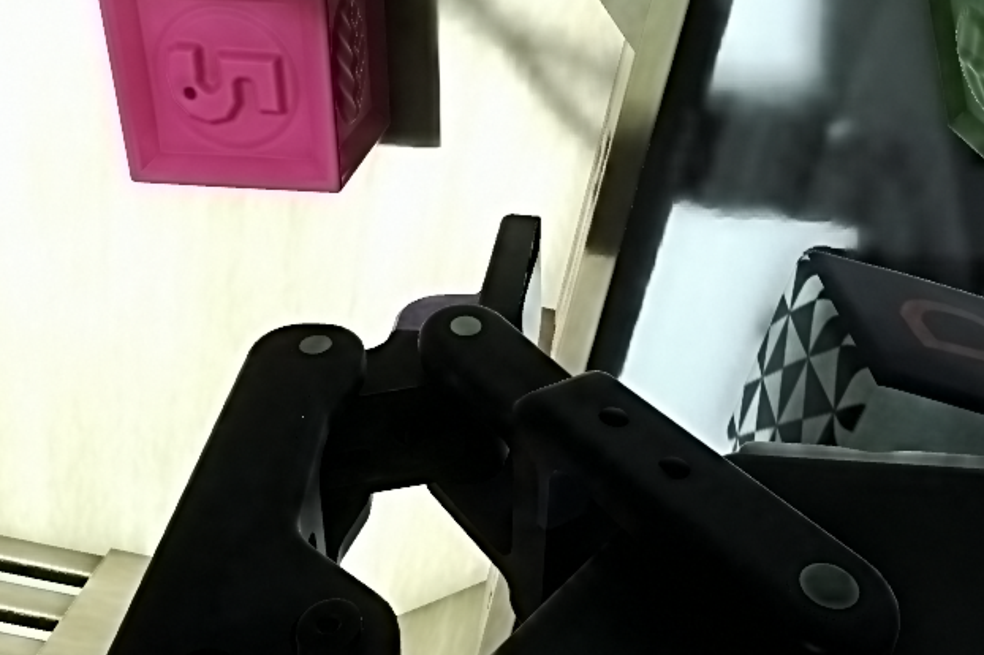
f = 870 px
Operator: For alignment with the pink block at <296, 26>, how should the TCP move across and up or down in its own frame, in mm? Tell me briefly.
Robot: The offset is 104mm to the left and 32mm up.
Operator: Is pixel <83, 371> located on the left relative to the gripper in this image? Yes or no?
Robot: yes
Operator: In the direction the gripper is pointing, how far off is the pink block at <296, 26>, in mm? Tell me briefly.
Robot: 46mm from the fingertips.
Operator: Forward gap along the approach axis between gripper tips and pixel <83, 371>, in mm? Tell me briefly.
Robot: Close to 96mm.
